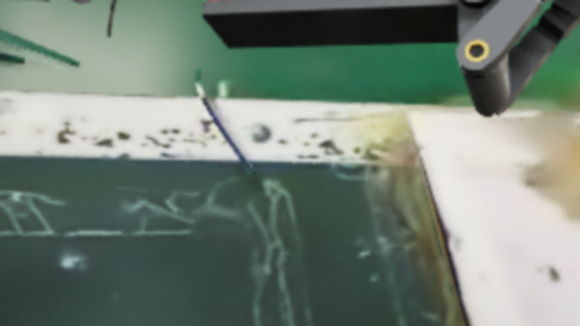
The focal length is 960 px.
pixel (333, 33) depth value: 28 centimeters.
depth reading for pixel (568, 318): 55 centimeters.
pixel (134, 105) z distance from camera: 59 centimeters.
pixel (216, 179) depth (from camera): 57 centimeters.
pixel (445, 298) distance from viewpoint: 55 centimeters.
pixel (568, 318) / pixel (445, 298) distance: 7 centimeters.
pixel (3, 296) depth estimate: 49 centimeters.
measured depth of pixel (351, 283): 54 centimeters.
